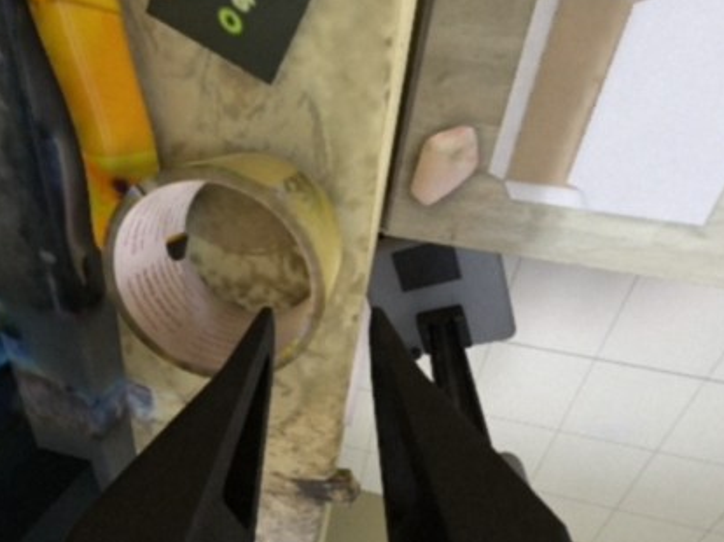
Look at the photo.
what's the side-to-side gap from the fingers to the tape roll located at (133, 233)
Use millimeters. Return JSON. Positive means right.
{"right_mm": -73}
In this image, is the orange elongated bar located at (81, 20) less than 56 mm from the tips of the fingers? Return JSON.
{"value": false}
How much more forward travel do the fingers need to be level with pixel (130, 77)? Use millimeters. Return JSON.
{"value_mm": 84}
